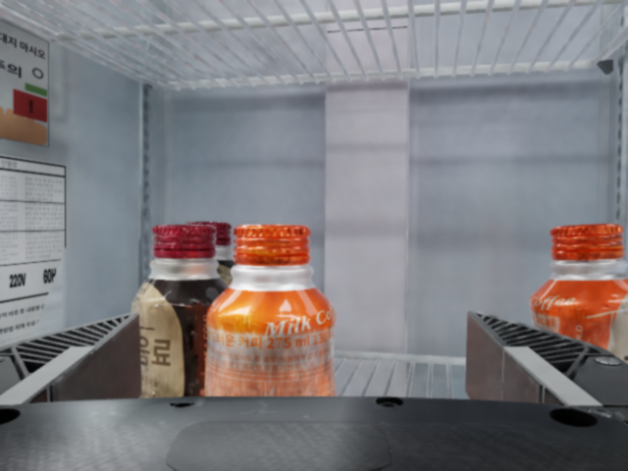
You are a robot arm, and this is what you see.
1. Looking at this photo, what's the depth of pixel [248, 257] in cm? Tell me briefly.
The camera is 26.5 cm from pixel [248, 257].
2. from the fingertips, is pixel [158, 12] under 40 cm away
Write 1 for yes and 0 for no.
1
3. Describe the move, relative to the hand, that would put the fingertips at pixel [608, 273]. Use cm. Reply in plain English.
About 16.3 cm to the right, 0.3 cm up and 11.1 cm forward.
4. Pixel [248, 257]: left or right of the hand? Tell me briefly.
left
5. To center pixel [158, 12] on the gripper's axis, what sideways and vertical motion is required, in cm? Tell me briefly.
You'd move 10.2 cm to the left and 16.6 cm up.
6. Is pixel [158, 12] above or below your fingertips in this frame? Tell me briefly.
Pixel [158, 12] appears above the fingertips in the frame.
